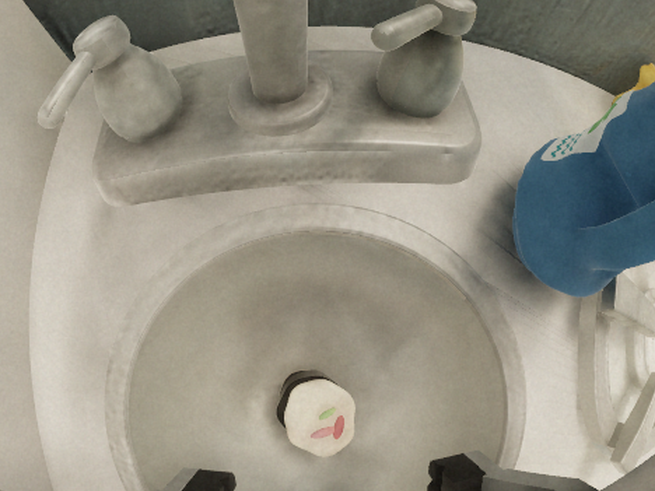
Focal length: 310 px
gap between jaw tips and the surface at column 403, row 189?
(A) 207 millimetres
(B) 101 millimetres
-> B
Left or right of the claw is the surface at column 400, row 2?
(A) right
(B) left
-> A
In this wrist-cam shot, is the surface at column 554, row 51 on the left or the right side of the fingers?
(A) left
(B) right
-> B
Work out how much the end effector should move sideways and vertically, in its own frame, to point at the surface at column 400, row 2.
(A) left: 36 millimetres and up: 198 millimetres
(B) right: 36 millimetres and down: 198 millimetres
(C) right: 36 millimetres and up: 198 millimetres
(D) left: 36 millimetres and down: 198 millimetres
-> C
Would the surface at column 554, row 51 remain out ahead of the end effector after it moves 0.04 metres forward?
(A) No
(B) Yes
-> A
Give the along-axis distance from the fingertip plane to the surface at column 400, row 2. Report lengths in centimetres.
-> 0.8 centimetres
